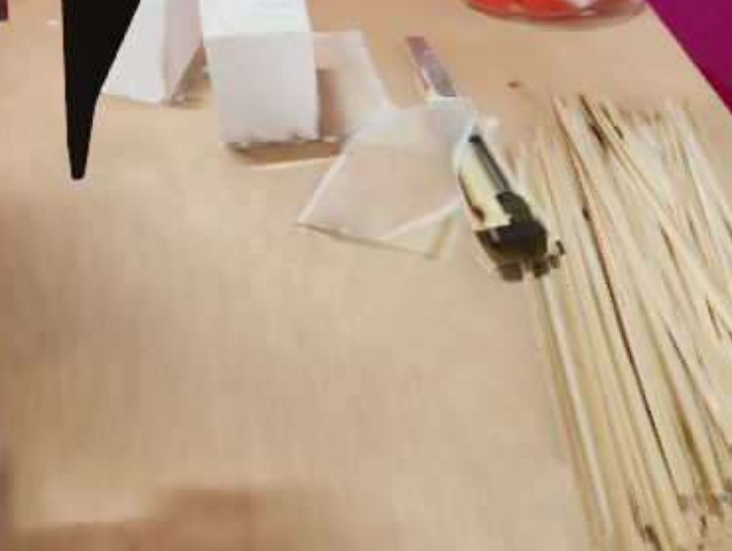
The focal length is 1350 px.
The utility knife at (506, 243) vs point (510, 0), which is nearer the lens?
The utility knife at (506, 243) is nearer.
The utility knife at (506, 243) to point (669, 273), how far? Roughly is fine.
approx 6 cm
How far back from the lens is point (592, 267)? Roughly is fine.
The camera is 52 cm from point (592, 267).
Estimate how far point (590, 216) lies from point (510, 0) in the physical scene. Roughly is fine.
My estimate is 20 cm.
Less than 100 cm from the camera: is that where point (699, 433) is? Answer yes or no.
yes
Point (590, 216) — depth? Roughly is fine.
The depth is 56 cm.
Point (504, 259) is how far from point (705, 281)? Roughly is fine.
8 cm or so.
